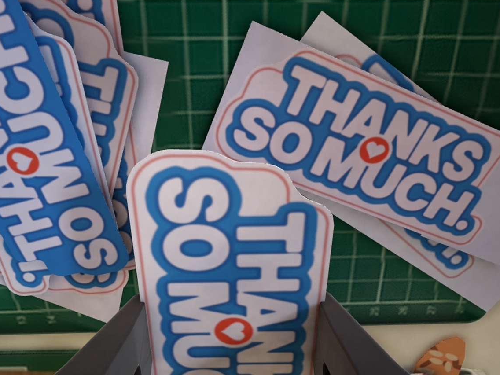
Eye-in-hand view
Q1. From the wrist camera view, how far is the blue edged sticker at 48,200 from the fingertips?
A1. about 6.2 cm

